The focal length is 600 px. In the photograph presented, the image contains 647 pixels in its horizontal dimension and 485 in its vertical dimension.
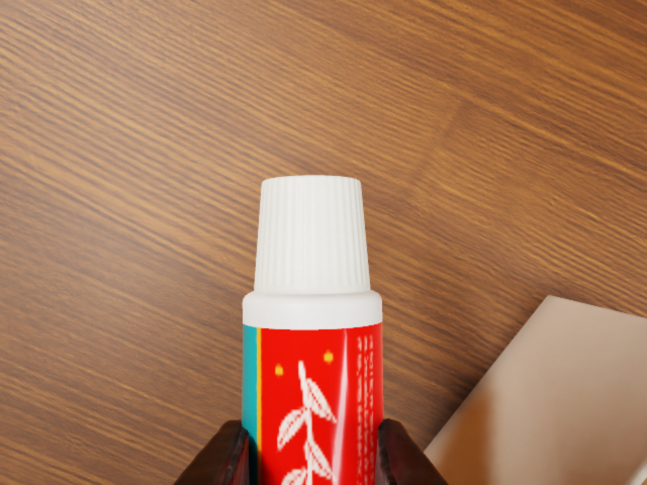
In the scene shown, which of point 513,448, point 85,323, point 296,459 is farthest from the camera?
point 85,323

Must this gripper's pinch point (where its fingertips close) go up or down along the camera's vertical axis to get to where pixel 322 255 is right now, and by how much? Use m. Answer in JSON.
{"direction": "up", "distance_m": 0.033}

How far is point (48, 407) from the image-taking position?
0.219 m

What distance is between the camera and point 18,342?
21.8cm

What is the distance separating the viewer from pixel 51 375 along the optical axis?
21.9cm

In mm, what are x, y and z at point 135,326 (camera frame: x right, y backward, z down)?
(-69, -219, 31)

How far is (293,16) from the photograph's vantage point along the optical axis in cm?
22.0

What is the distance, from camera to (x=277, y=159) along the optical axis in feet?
0.723

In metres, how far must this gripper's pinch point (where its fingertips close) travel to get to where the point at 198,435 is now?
0.134

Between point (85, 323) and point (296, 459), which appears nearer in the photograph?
point (296, 459)

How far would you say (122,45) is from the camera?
0.715 ft

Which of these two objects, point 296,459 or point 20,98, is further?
point 20,98

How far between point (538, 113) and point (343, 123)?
0.073m

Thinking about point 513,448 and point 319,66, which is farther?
point 319,66

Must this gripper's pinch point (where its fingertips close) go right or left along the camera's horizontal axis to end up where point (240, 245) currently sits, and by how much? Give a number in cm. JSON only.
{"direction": "left", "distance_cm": 2.9}

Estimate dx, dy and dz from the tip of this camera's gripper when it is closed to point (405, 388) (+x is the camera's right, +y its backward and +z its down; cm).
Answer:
(3.2, -12.4, 2.0)

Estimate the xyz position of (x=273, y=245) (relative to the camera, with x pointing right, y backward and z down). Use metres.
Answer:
(-0.007, -0.090, 0.000)

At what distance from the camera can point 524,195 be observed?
0.733 feet

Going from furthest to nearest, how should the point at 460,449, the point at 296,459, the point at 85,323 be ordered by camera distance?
the point at 85,323 > the point at 460,449 > the point at 296,459

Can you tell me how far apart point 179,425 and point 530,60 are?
0.615 feet

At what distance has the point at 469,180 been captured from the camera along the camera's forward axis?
8.77 inches

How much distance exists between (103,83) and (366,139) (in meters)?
0.098

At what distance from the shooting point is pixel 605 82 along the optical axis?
0.224 m

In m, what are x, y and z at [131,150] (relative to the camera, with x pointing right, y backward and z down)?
(-0.070, -0.218, -0.034)

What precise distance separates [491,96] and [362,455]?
0.169m

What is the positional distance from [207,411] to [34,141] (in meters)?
0.117
